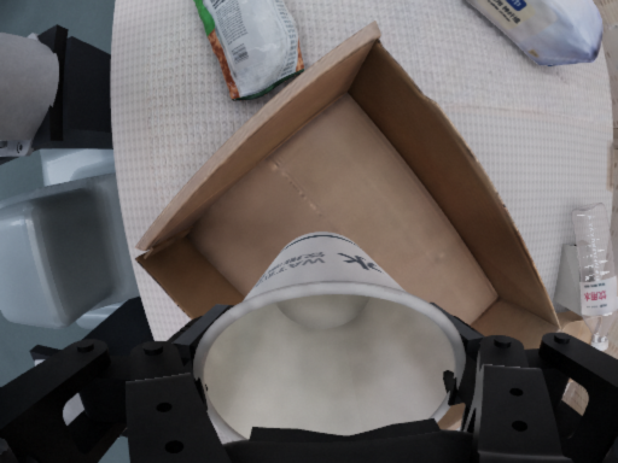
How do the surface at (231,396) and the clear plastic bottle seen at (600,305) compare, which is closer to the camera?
The surface at (231,396)
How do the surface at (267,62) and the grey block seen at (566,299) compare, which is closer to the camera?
The surface at (267,62)
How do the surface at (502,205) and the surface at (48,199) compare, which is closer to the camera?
The surface at (502,205)
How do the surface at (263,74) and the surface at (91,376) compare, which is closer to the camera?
The surface at (91,376)
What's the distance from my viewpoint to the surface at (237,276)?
331 millimetres
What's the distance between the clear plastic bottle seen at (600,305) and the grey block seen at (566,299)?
70 millimetres
